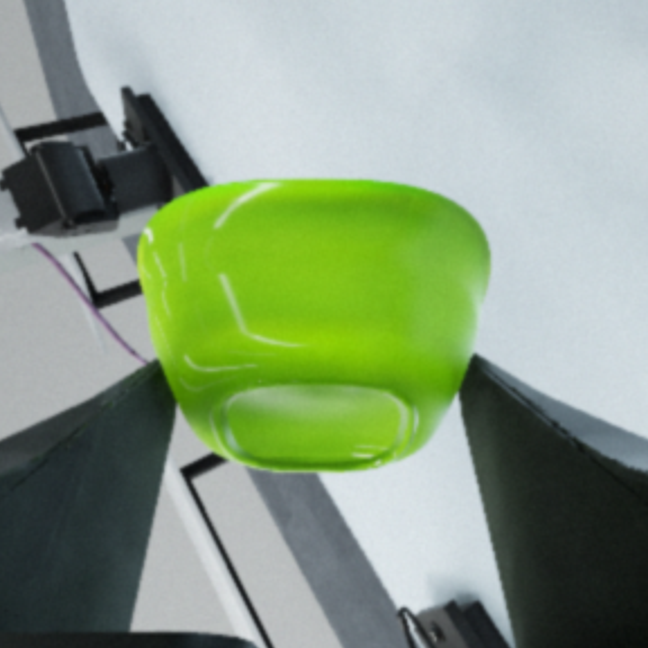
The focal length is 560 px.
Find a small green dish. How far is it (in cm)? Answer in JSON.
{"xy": [289, 363], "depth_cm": 11.9}
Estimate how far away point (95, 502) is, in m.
0.104
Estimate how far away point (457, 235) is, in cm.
13.0
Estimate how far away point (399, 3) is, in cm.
26.1
